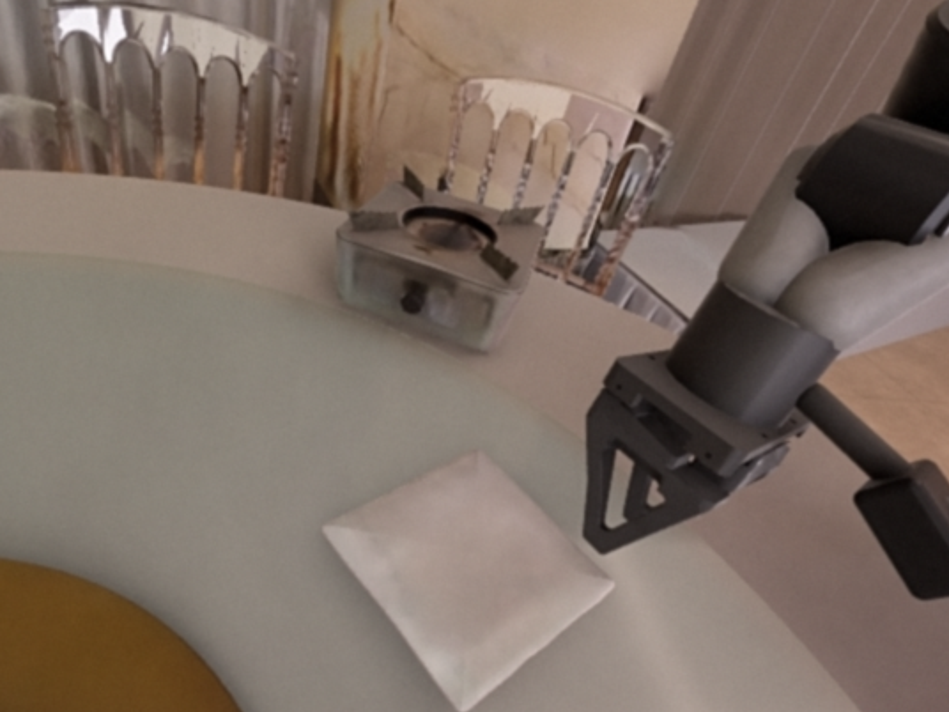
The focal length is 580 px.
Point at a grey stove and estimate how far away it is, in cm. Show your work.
Pixel: (415, 268)
Edge pixels: (343, 222), (527, 283)
Size in pixels = √((527 - 343)² + (283 - 222)²) = 194 px
Real size ≈ 17.3 cm
Depth = focal length × real size / size in pixels = 580 × 17.3 / 194 = 51.7 cm
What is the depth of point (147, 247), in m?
0.572
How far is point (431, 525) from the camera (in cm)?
33.8
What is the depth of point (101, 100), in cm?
170.9
